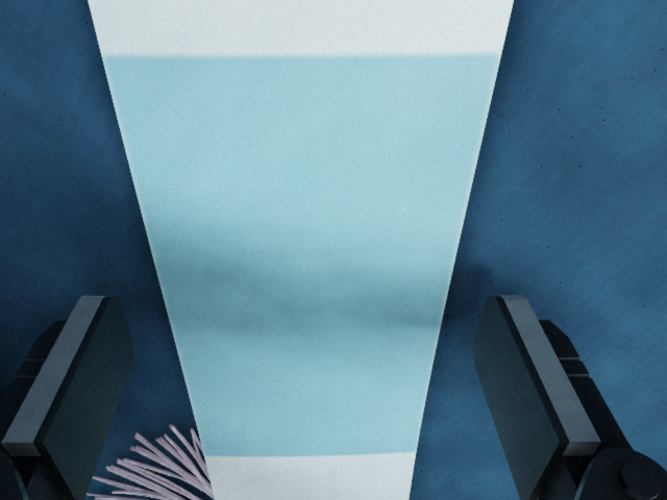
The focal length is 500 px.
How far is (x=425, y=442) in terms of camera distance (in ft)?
0.535

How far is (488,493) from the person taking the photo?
182 mm

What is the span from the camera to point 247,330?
0.126 meters

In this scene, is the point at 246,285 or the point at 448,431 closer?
the point at 246,285

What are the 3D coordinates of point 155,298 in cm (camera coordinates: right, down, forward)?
(-4.5, 1.2, 12.4)

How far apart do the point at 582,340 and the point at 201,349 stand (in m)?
0.102

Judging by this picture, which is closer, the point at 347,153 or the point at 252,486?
the point at 347,153

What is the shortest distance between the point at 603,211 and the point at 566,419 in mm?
51

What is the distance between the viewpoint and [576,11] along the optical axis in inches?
3.48

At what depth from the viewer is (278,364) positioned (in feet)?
0.441

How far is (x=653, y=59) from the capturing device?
94 millimetres

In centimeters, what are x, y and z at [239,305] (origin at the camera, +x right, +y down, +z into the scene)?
(-2.3, 1.4, 12.1)

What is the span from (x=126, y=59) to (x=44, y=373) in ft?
0.190

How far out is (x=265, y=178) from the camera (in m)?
0.099

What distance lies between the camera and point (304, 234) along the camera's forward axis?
10.8 centimetres

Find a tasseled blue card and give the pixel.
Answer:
(244, 176)

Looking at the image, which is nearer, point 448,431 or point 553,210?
point 553,210
